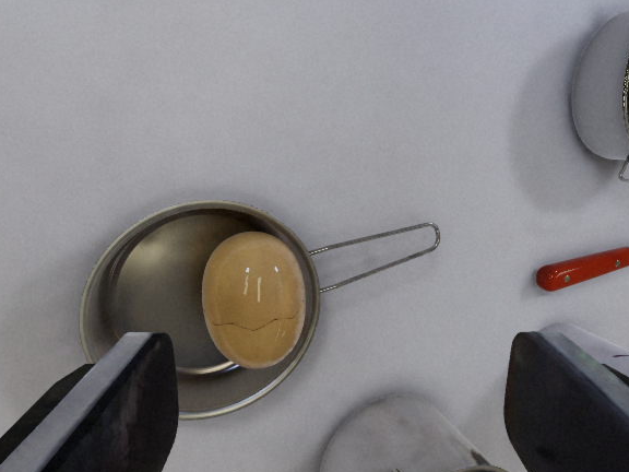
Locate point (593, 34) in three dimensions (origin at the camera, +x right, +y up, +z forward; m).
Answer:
(0.171, 0.123, 0.252)

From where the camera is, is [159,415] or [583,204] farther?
[583,204]

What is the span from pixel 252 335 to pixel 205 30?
0.13 m

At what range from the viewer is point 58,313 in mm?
181

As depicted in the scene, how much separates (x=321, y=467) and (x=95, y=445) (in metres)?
0.23

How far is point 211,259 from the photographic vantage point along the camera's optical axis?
0.17 meters

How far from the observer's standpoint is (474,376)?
0.930ft

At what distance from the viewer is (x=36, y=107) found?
0.16m

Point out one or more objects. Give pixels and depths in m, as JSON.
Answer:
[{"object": "small silver pot", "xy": [608, 46], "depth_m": 0.233}, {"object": "brown egg", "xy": [275, 349], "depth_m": 0.173}, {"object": "fork", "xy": [585, 270], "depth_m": 0.280}]

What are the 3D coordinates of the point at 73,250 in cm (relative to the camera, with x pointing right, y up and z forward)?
(-10.2, -0.6, 17.7)

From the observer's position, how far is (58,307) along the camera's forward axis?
0.591 ft

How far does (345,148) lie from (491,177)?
99 millimetres

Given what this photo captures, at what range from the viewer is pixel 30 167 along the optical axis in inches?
6.49

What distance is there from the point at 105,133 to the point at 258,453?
7.23 inches

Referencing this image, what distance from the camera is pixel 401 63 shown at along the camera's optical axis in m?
0.21

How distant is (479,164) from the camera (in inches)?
9.60

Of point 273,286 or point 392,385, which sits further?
point 392,385

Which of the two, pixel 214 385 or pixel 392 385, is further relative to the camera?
pixel 392 385
